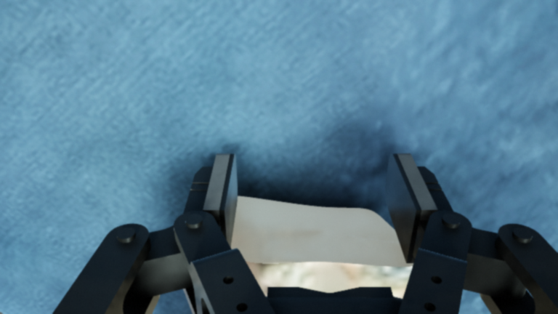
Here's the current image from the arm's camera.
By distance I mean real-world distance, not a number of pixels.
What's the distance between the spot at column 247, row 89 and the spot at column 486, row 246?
9.4cm
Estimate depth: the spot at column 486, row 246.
13.8cm
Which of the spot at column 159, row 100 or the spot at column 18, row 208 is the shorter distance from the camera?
The spot at column 159, row 100
